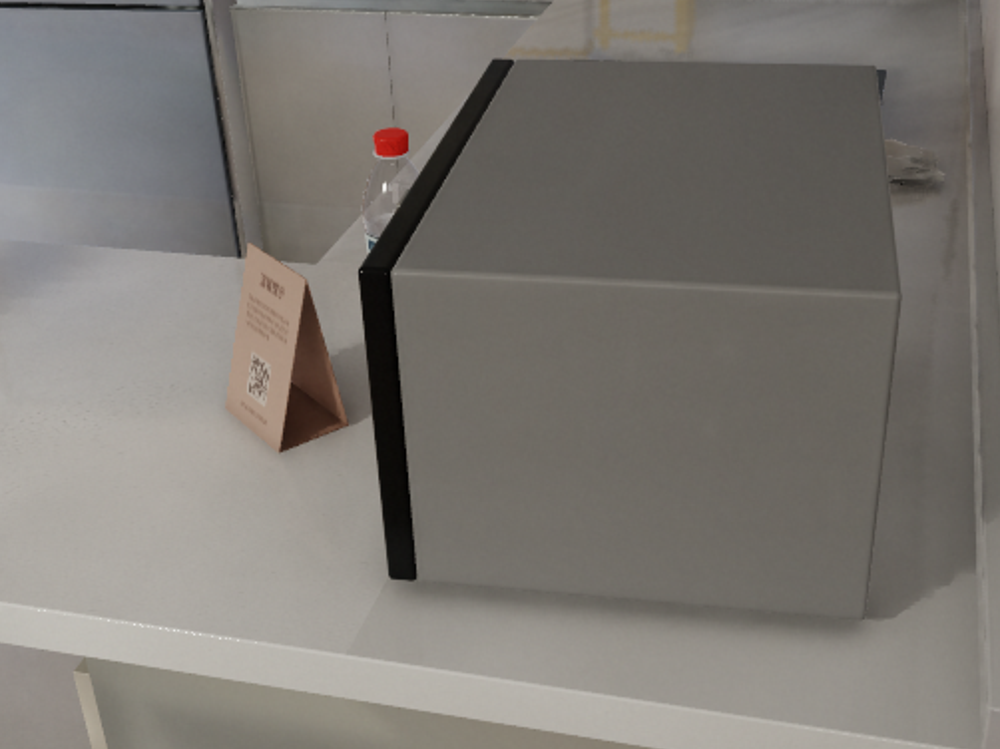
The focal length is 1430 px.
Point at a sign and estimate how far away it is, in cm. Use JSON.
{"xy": [277, 321], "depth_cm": 120.6}
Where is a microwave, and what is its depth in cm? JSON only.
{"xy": [528, 301], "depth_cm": 90.5}
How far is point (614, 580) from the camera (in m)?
1.003
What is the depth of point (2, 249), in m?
1.621
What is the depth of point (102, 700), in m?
1.105
